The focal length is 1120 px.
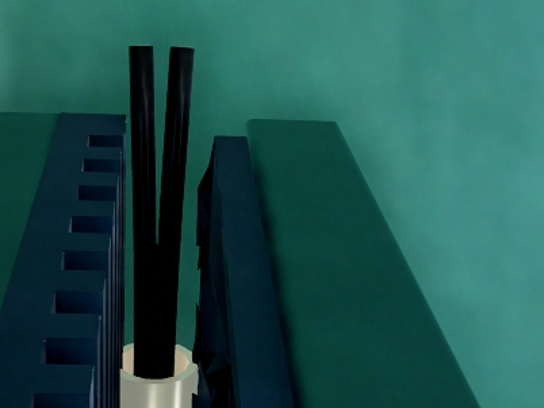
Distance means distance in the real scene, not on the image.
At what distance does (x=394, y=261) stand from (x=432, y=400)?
12 millimetres

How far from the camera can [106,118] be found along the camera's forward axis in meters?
0.068

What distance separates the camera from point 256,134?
6.7cm

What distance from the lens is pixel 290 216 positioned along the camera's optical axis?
5.5 centimetres

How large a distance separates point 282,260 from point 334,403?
1.2 centimetres

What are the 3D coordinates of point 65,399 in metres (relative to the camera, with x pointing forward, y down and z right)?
(0.039, 0.007, -0.007)

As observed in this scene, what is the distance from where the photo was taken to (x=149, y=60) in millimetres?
65

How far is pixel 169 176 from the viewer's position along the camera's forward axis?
0.067 meters

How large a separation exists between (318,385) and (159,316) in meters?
0.031

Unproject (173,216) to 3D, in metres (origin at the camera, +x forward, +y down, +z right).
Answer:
(0.068, 0.001, -0.006)

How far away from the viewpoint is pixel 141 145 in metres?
0.067

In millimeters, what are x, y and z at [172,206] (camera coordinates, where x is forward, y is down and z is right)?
(68, 0, -6)

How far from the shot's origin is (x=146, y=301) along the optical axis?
7.0cm

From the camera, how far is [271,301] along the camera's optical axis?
48 millimetres

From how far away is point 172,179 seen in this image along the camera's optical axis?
67mm
